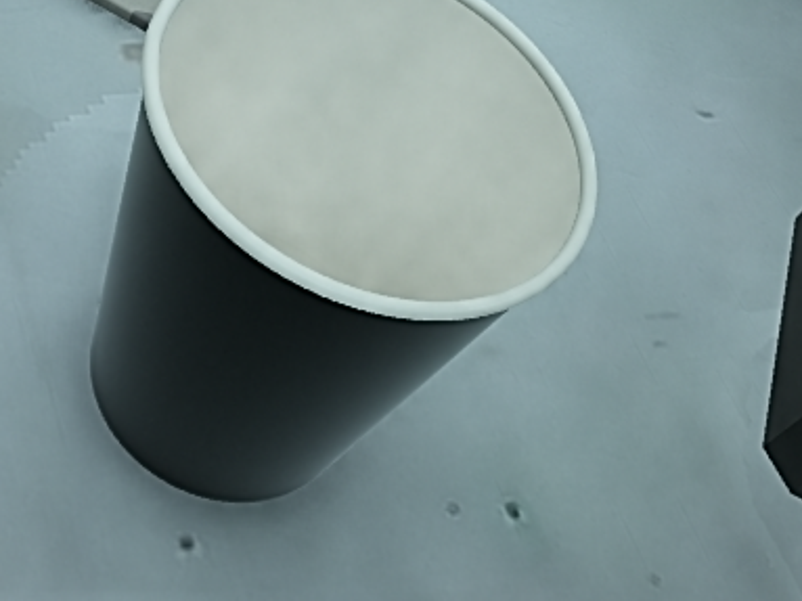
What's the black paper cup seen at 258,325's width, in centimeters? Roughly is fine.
~11 cm.
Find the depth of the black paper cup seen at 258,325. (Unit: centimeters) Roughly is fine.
~25 cm.
